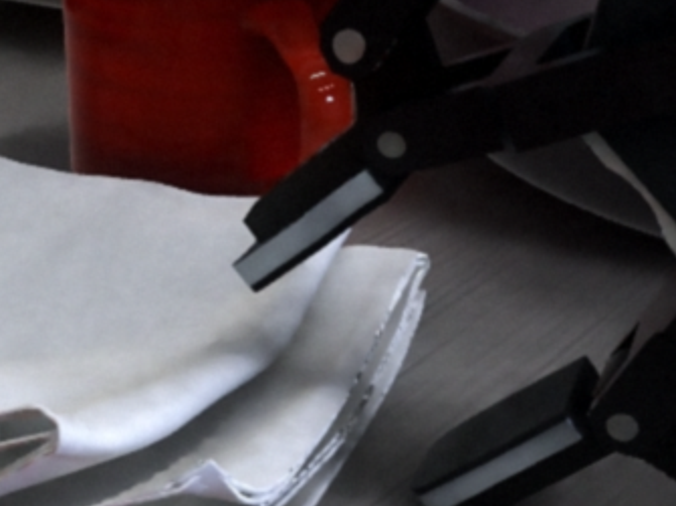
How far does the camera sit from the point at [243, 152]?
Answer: 372 mm.
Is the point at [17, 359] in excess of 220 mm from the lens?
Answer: Yes.
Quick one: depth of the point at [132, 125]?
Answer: 371 mm.
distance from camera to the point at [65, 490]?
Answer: 256 mm.
